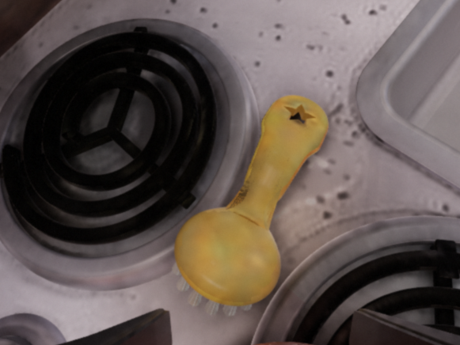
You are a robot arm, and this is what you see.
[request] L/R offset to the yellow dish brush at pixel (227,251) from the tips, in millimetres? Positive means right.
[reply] -9
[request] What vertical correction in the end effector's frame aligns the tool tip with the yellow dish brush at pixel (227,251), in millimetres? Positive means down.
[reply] 16
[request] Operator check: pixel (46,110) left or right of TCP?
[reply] left
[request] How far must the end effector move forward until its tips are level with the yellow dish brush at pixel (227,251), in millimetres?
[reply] 43
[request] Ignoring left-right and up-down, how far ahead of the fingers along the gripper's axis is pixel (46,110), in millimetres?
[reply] 120
